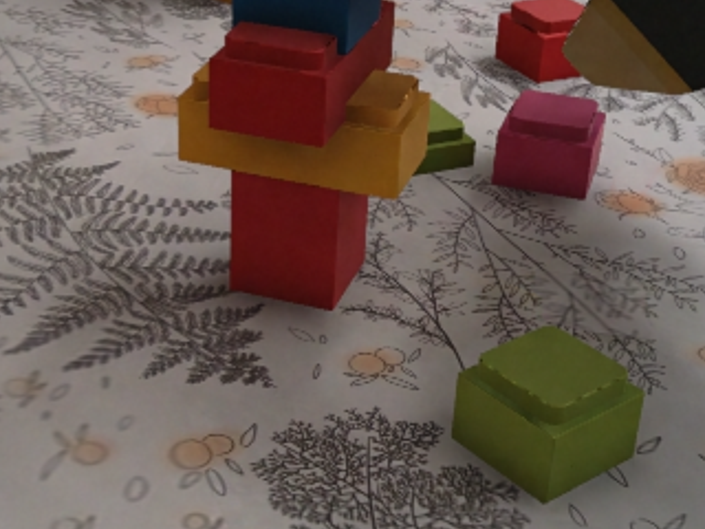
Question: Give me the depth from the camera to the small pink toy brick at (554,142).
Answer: About 450mm.

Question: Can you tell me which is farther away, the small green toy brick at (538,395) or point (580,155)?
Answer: Point (580,155), I'd say.

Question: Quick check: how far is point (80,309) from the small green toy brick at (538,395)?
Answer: Approximately 138mm.

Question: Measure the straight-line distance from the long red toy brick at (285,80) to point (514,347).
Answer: About 87mm, straight-line.

